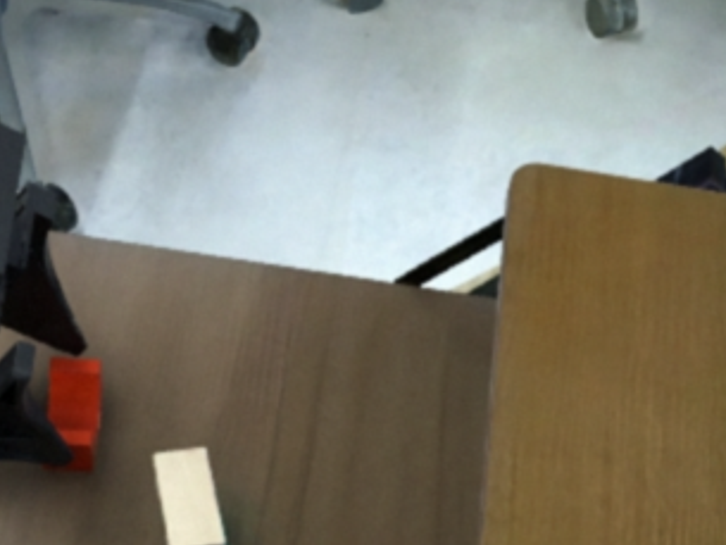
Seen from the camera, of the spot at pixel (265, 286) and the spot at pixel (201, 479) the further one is the spot at pixel (265, 286).
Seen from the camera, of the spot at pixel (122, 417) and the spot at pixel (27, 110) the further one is the spot at pixel (27, 110).
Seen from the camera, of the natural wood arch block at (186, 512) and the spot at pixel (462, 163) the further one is the spot at pixel (462, 163).
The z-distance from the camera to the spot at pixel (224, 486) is 92.6 centimetres.
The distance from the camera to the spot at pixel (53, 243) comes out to 102.6 centimetres.
